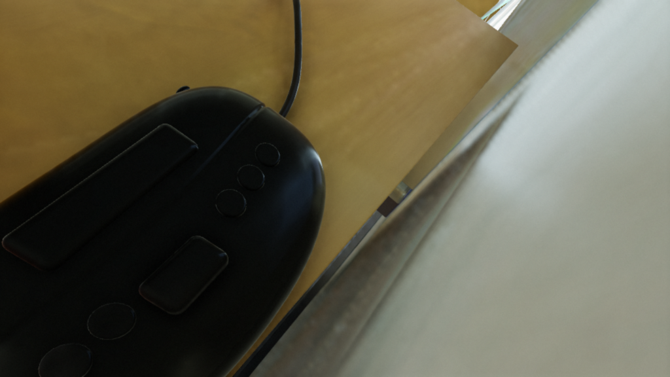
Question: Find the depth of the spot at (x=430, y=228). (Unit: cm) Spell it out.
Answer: seventeen centimetres

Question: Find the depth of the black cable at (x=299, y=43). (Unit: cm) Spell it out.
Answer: sixteen centimetres

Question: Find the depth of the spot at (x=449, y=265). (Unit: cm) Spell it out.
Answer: ten centimetres

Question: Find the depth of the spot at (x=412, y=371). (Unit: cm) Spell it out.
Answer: seven centimetres

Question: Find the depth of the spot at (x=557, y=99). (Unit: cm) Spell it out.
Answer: fourteen centimetres

